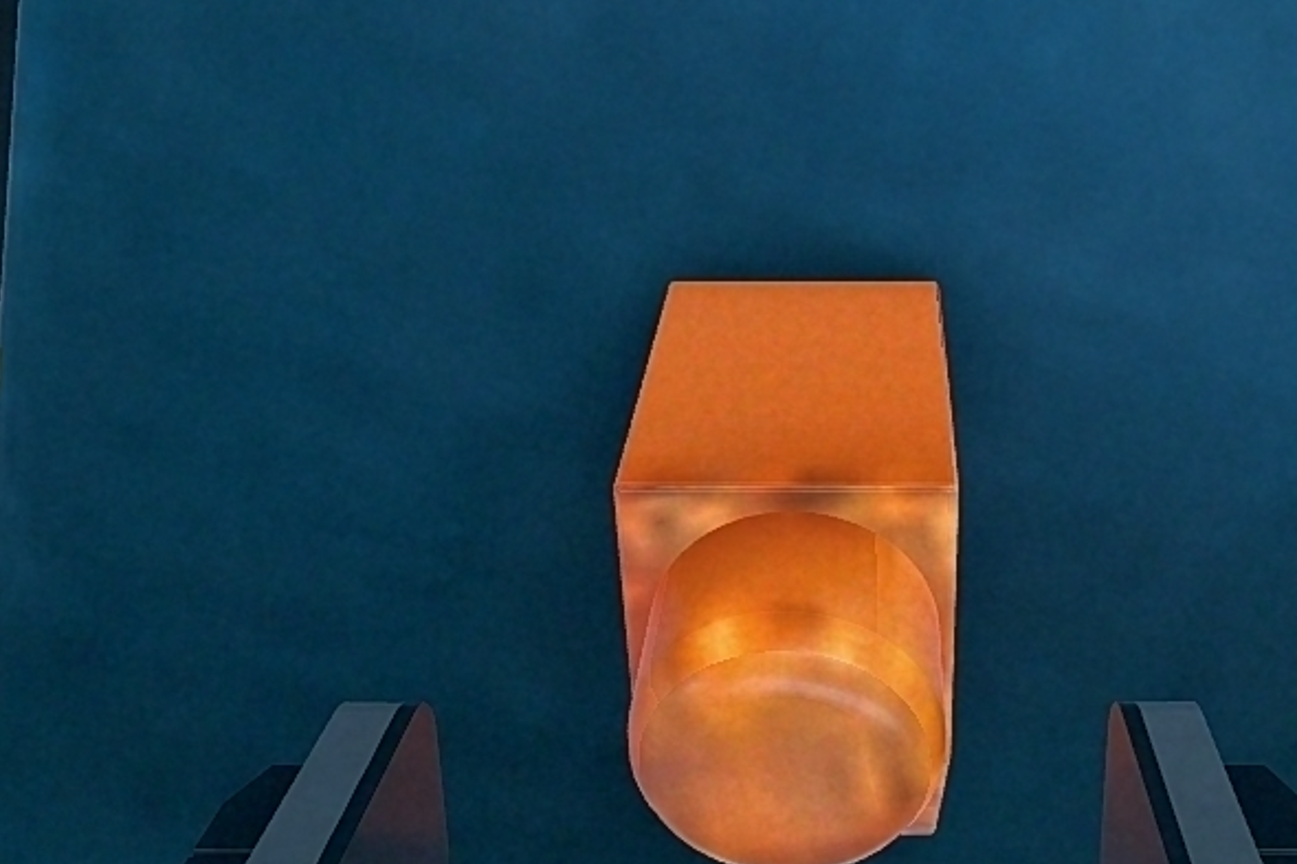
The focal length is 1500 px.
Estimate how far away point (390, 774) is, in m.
0.117
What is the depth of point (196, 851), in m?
0.113
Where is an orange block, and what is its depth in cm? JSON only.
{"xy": [744, 643], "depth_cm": 11.4}
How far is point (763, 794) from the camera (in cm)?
11.8
